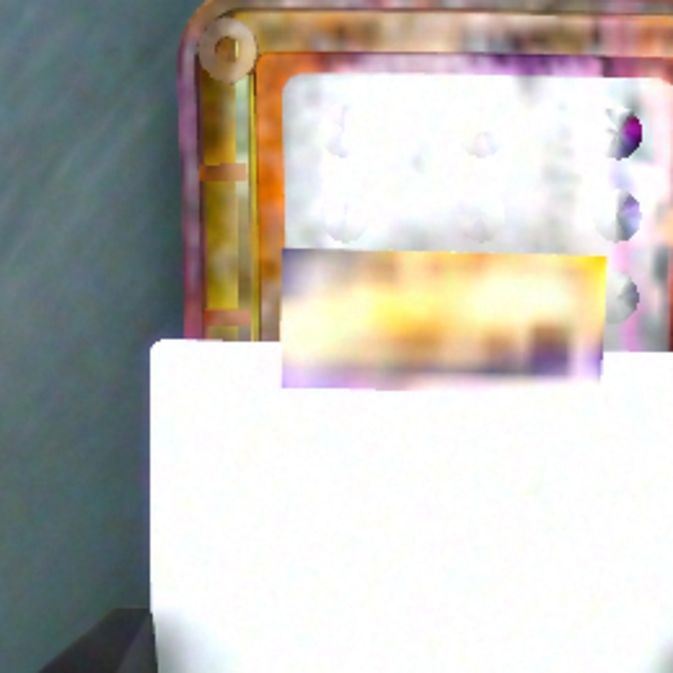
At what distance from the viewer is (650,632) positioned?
11.4 centimetres

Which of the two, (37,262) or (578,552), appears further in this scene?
(37,262)

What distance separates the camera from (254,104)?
140mm

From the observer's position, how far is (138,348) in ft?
0.494

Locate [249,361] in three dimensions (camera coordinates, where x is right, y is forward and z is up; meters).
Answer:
(-0.006, 0.113, -0.002)

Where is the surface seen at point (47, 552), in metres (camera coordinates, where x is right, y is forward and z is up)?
(-0.029, 0.154, -0.022)

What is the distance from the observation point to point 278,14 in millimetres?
139

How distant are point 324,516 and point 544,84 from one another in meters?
0.047

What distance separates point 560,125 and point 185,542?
0.172ft

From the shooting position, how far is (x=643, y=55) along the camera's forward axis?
5.40 inches

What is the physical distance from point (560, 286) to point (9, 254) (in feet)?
0.205

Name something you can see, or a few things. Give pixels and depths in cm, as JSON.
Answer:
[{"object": "white rectangular panel", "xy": [526, 586], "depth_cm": 11.4}]

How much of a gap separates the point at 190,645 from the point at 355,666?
13mm

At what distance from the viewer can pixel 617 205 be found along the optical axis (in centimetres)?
13.8

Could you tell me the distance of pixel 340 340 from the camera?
11.3 centimetres

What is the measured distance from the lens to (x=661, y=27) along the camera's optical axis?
5.39 inches
